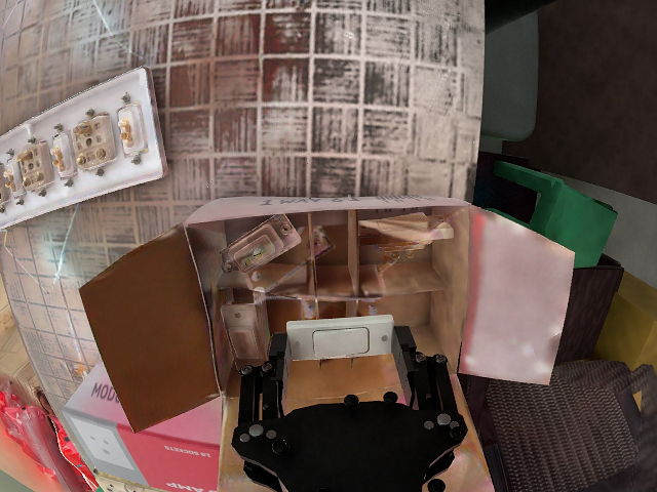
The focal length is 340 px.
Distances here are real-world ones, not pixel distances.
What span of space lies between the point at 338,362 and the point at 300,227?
0.098 meters

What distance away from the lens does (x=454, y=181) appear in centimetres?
22.6

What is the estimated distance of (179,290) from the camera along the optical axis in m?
0.163

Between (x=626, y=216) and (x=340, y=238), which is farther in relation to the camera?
(x=626, y=216)

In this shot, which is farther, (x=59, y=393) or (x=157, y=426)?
(x=59, y=393)

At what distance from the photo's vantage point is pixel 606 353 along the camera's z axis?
714mm

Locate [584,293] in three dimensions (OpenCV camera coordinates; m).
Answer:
(0.672, 0.125, 0.704)

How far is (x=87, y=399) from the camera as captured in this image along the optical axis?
0.732 feet

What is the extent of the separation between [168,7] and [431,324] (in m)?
0.313

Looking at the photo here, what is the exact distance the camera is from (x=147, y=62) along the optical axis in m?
0.192

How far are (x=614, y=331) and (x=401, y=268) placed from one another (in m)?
0.915

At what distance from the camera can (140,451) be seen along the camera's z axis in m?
0.212

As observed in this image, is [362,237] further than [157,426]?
No

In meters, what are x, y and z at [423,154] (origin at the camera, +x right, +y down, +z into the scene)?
(0.065, -0.063, 0.220)

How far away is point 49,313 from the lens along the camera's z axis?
0.844 ft

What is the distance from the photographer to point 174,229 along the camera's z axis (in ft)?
0.519

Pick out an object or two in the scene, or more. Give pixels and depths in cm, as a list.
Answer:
- white assembled switchboard (89, 127): 18.9 cm
- white switch module (369, 334): 17.4 cm

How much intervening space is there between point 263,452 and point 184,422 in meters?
0.163
